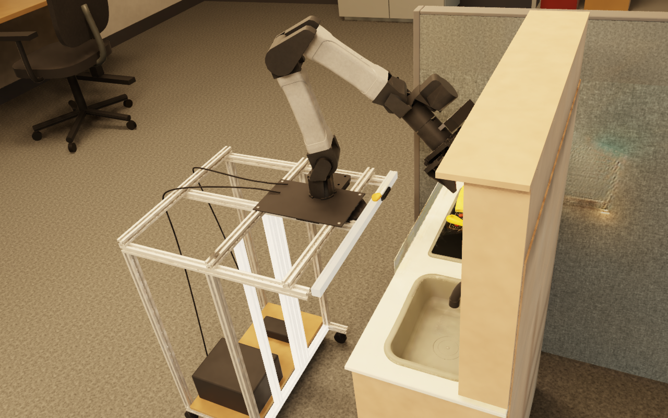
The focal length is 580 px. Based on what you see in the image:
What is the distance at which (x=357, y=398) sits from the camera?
1.083m

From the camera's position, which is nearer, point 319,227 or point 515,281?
point 515,281

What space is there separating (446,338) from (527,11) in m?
0.793

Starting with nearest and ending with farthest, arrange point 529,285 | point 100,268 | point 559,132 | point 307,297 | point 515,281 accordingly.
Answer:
point 515,281 < point 529,285 < point 559,132 < point 307,297 < point 100,268

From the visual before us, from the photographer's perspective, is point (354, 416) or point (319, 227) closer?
point (354, 416)

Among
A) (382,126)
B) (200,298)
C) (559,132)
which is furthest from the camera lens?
(382,126)

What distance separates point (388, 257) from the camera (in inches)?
90.53

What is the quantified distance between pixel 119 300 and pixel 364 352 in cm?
151.5

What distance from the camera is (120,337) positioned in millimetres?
2095

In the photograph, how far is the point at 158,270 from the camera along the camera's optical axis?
2.387 meters

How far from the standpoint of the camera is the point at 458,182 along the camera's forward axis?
146.2 cm

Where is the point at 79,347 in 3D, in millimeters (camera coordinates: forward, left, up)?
(2076, 914, -498)

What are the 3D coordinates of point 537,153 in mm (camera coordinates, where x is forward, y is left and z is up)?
(720, -253, 69)

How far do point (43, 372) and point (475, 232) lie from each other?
1.805m

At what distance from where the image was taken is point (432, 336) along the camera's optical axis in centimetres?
114.4

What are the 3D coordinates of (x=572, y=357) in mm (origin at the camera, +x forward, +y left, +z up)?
(1798, -742, -461)

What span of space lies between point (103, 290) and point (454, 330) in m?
1.652

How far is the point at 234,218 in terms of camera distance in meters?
2.639

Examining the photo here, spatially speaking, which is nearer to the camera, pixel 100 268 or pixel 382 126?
pixel 100 268

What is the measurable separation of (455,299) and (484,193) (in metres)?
0.325

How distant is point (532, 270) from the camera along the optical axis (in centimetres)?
85.8

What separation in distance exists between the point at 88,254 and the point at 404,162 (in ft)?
5.020

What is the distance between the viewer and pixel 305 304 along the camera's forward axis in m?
2.132
